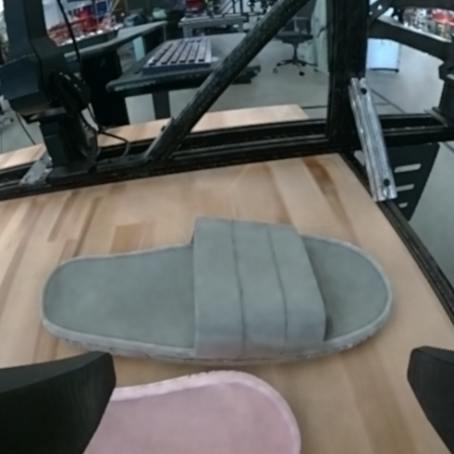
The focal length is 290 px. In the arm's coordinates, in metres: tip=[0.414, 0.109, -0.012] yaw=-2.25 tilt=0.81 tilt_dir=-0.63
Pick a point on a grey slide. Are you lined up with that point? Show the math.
Grey slide: at (344, 298)
Spot straight below the gripper: (266, 415)
Gap right in the picture: about 0.056 m
Gap up in the picture: about 0.076 m
Picture right, in the arm's axes = (cos(yaw), sin(yaw)) = (cos(-2.25), sin(-2.25)) = (-0.628, -0.778)
Picture up, in the arm's axes = (-sin(yaw), cos(yaw)) = (0.778, -0.628)
Move = gap right * picture right + gap up * picture up = 0.056 * (-0.628, -0.778) + 0.076 * (0.778, -0.628) = (0.024, -0.091) m
New position = tip + move = (0.414, 0.109) + (0.024, -0.091) = (0.438, 0.018) m
Length of the move = sqrt(0.024^2 + (-0.091)^2) = 0.094 m
Lined up (within 0.02 m)? 0.094 >= 0.02, so no
